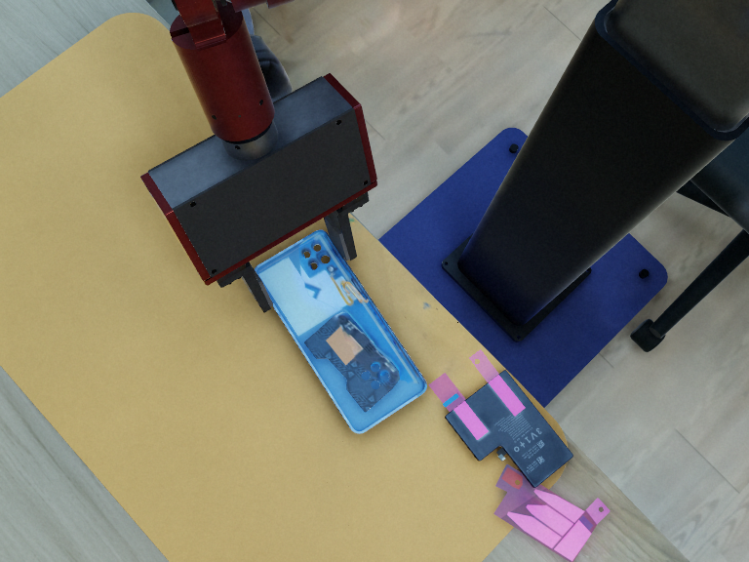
the blue phone back cover real width: 0.07 m.
the black phone battery z distance from camera: 0.63 m.
the cut pink sheet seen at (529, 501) z distance from camera: 0.63 m.
the blue phone back cover observed depth: 0.65 m.
